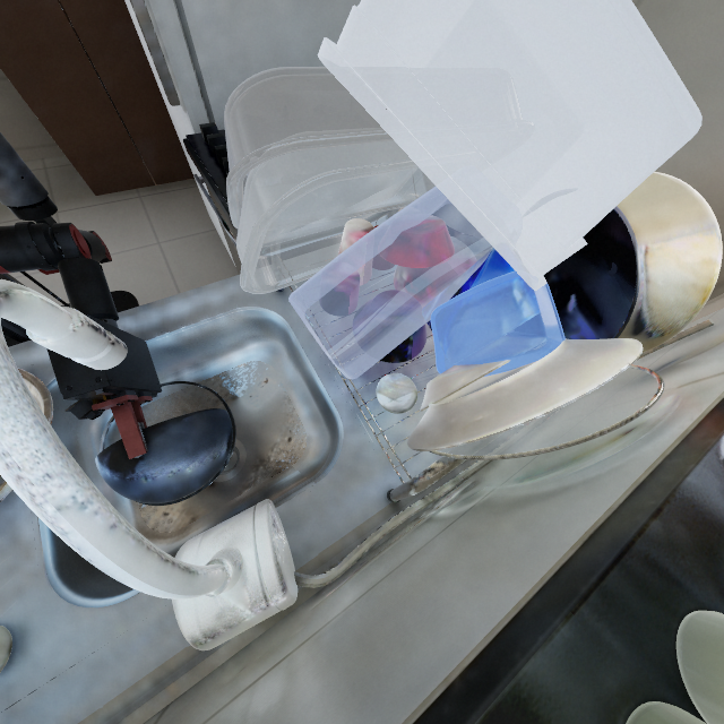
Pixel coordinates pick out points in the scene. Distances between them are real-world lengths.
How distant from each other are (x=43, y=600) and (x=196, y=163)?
919 mm

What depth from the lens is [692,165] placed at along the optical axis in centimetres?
60.2

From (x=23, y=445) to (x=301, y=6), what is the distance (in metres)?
1.196

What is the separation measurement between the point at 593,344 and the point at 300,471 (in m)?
0.497

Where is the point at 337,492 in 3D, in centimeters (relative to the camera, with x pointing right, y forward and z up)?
(-3.8, 43.4, -20.6)

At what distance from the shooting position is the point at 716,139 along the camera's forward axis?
0.564m

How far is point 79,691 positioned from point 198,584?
0.335 m

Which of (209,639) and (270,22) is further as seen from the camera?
(270,22)

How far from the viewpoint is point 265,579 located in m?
0.239

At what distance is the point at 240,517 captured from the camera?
0.917 ft

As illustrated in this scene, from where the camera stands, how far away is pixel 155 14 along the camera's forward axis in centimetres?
64.9

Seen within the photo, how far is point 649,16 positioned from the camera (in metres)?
0.572

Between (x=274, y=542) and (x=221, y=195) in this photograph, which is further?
(x=221, y=195)

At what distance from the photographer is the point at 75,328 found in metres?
0.164

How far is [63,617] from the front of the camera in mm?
334

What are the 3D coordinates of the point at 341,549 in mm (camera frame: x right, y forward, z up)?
(-30, 391, -265)

